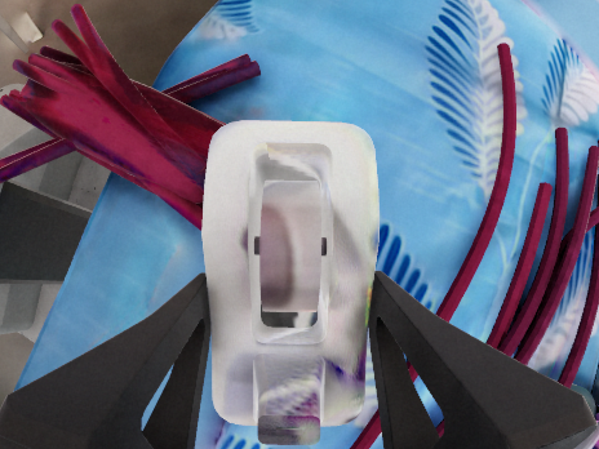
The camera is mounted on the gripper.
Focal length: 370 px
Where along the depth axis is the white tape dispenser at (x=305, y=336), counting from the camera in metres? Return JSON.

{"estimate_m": 0.114}

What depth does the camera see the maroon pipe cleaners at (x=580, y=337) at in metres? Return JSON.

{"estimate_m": 0.123}

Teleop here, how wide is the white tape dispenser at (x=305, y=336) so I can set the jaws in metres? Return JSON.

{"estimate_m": 0.049}

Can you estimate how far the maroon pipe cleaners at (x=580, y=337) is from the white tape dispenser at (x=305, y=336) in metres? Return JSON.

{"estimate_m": 0.132}

